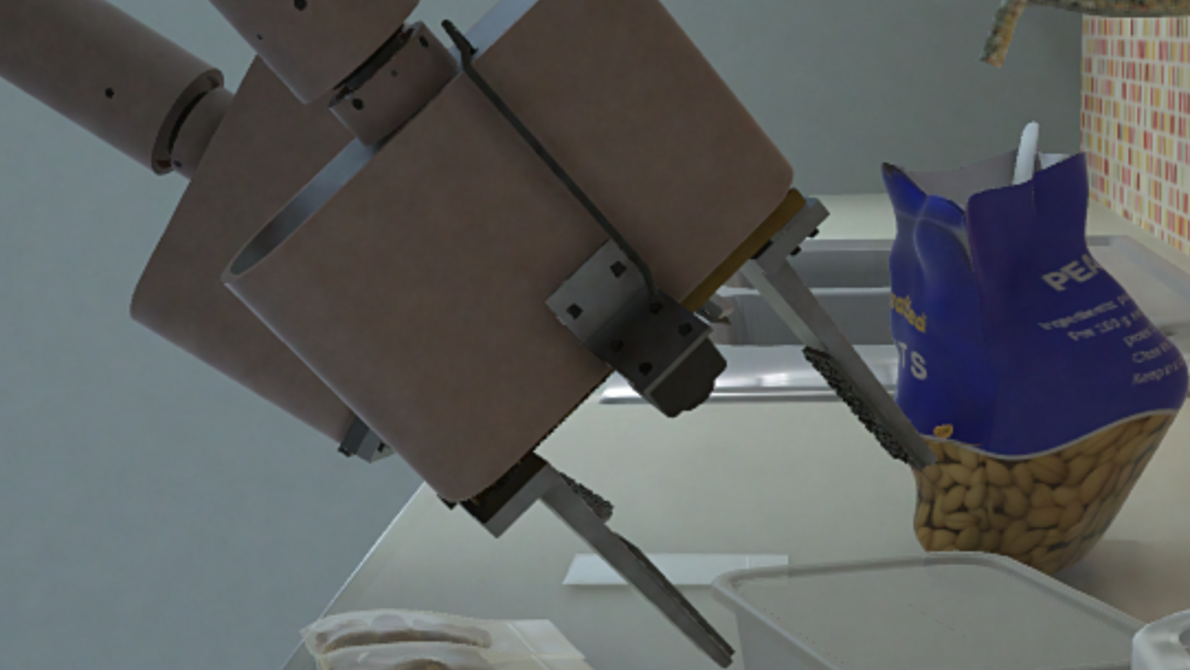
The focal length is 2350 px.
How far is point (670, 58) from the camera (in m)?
0.690
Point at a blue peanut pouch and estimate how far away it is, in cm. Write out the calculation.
Pixel: (980, 293)
Endpoints: (896, 377), (1173, 342)
Apparent size = sqrt((1173 - 896)^2 + (377 - 342)^2) = 279 px
Real size ≈ 11.9 cm
Depth = focal length * real size / apparent size = 2350 * 11.9 / 279 = 100.2 cm
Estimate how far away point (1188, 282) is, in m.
2.137
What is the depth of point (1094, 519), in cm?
101.0
